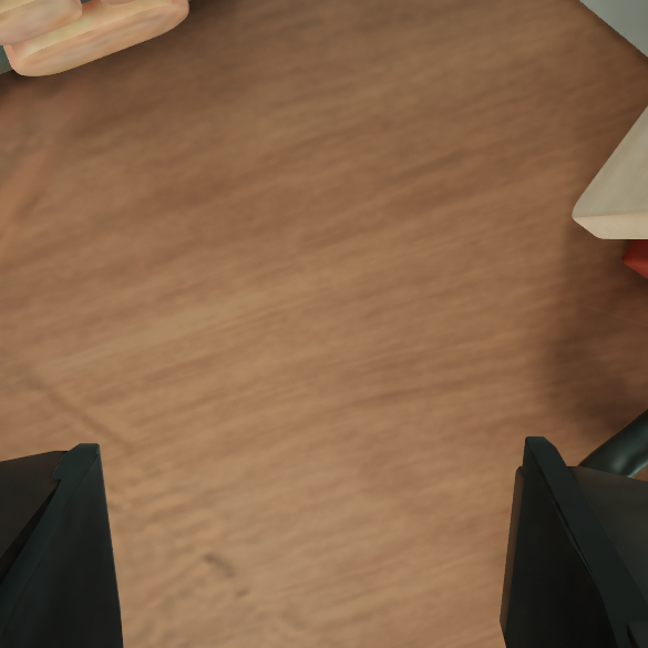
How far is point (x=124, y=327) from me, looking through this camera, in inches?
The depth is 7.4 in.
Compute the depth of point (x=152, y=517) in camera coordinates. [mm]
194 mm.
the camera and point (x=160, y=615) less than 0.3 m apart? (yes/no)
Yes
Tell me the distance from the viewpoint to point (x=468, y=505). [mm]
195 mm or so.
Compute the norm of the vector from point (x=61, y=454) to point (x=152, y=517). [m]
0.128 m
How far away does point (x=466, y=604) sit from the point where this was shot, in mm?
It's roughly 198 mm from the lens.
